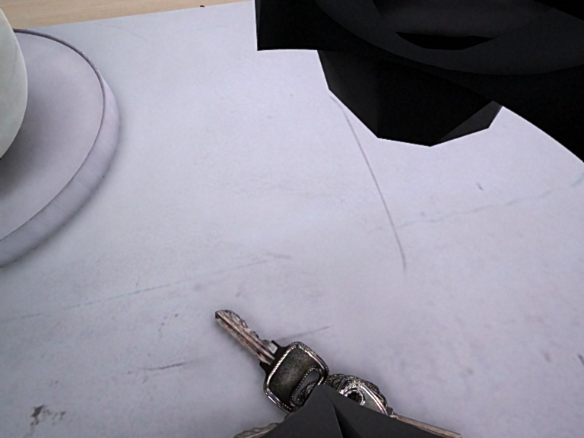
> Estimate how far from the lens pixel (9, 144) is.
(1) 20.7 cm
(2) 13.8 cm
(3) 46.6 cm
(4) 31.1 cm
2
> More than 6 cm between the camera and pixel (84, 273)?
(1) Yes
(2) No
1
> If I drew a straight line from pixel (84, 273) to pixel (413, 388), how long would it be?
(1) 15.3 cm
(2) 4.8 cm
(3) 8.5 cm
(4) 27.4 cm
1
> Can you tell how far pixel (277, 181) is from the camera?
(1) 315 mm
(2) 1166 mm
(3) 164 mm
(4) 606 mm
3
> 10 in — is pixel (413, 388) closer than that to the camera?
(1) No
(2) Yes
2
